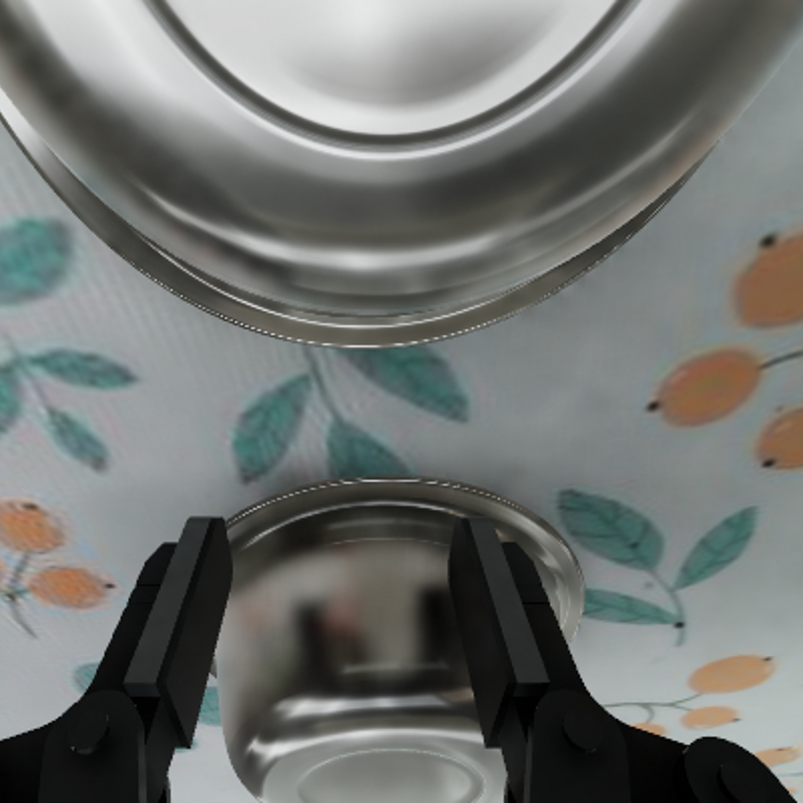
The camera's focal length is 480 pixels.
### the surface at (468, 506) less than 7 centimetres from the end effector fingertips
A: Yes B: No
A: Yes

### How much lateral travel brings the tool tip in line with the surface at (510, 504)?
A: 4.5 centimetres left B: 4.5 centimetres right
B: 4.5 centimetres right

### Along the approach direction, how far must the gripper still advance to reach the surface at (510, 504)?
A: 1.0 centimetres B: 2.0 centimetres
B: 2.0 centimetres

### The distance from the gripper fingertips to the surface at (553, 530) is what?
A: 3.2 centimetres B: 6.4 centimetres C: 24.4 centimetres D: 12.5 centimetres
B: 6.4 centimetres

